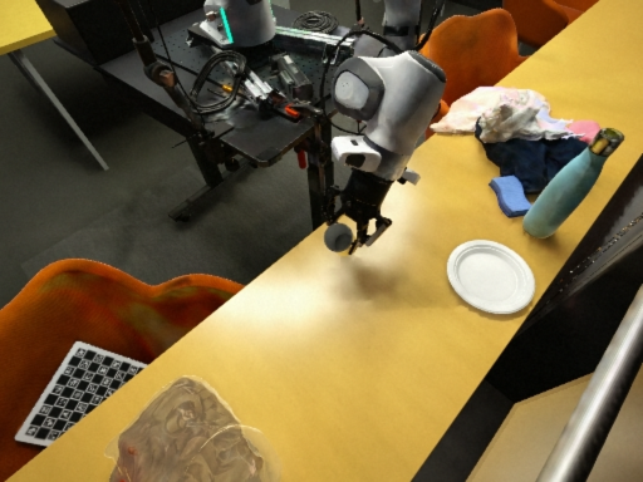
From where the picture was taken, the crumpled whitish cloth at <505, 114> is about 847 mm away.
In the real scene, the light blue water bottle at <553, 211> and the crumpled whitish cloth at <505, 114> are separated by 304 mm, point to point.
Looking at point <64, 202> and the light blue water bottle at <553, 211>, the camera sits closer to the light blue water bottle at <553, 211>.
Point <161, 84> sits 597 mm from the camera.
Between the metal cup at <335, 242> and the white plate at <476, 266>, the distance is 312 mm.
